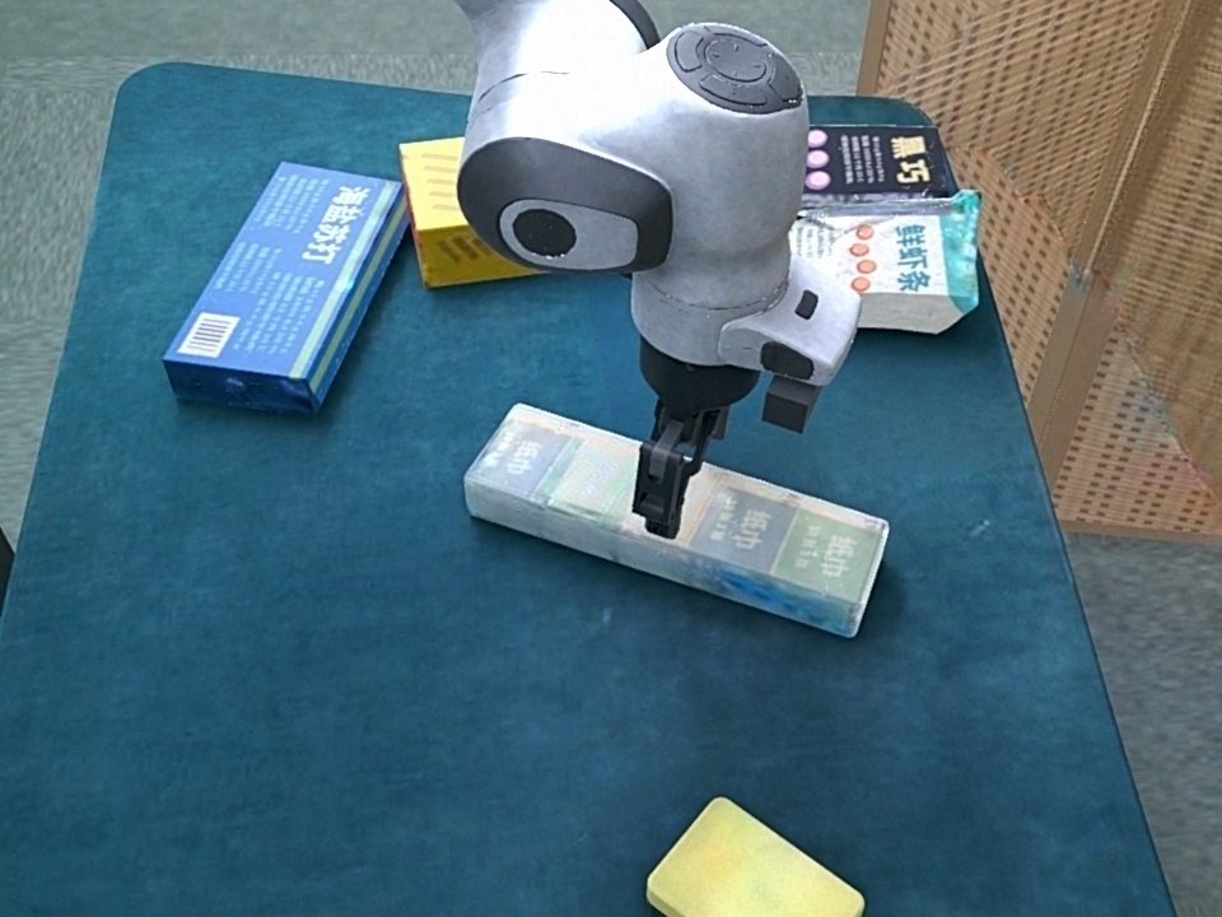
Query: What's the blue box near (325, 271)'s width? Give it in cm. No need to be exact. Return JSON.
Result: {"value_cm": 11}
